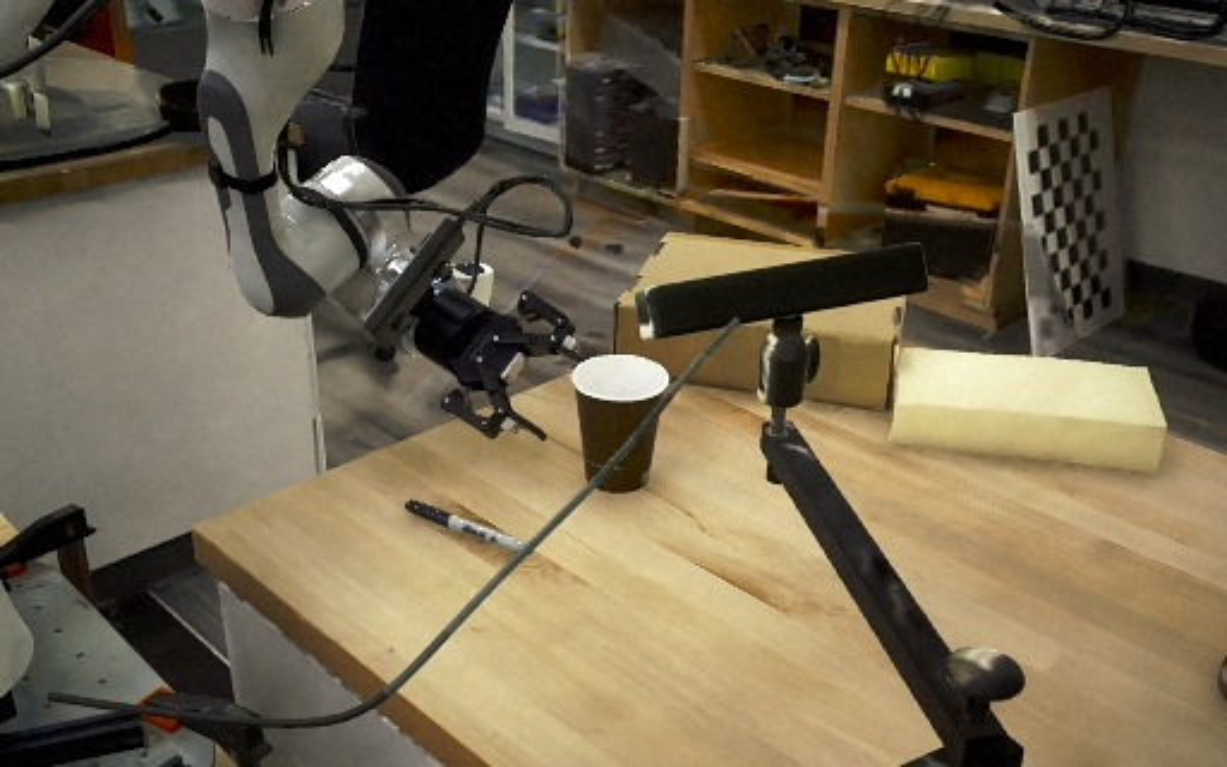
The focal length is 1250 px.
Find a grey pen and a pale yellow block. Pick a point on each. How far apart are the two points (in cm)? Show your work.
Grey pen: pixel (470, 530), depth ≈ 108.7 cm
Pale yellow block: pixel (1105, 423), depth ≈ 120.4 cm
Gap in the image plane ≈ 60.5 cm
Depth gap = 120.4 - 108.7 = 11.7 cm
Distance = √(gap in the image plane² + depth gap²) = √(60.5² + 11.7²) = 61.6 cm
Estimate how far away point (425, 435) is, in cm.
125.7
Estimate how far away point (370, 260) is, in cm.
121.8
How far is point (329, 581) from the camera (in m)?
1.030
